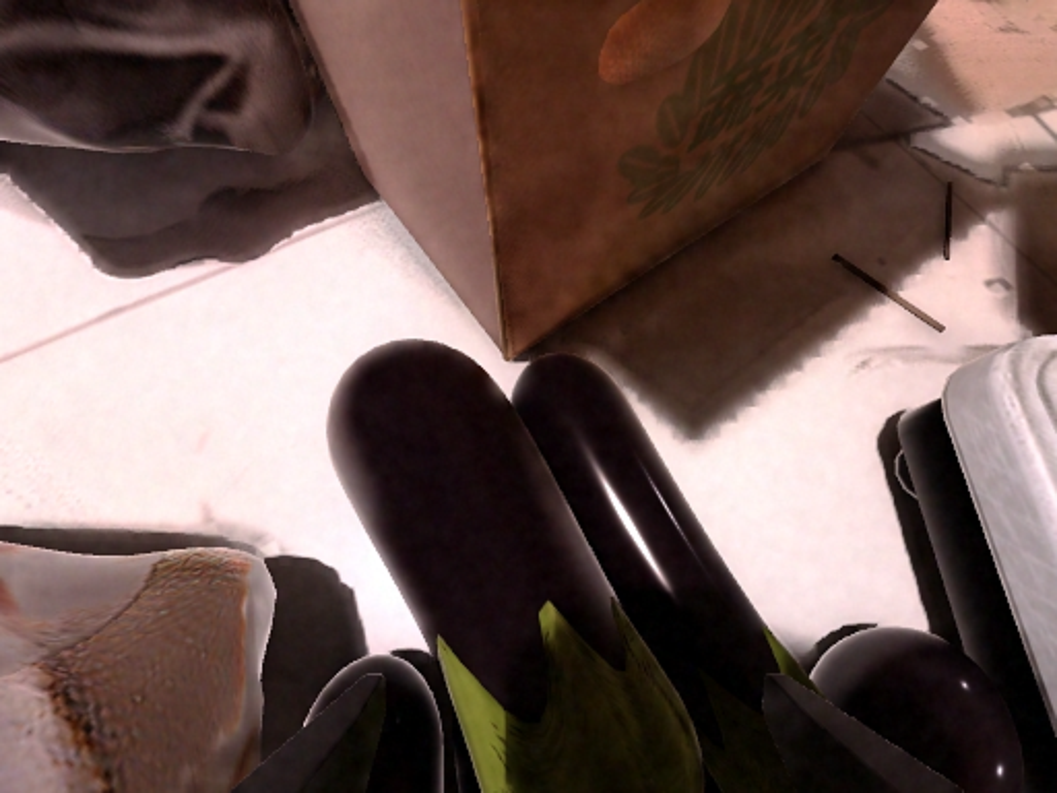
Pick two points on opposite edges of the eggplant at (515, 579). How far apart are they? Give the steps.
True size ≈ 5.9 cm
Edges: (417, 625), (590, 546)
Size in the image = √((590 - 417)² + (625 - 546)²) = 190 px
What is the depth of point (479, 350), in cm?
28.1
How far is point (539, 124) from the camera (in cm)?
14.3
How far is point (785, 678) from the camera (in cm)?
9.8
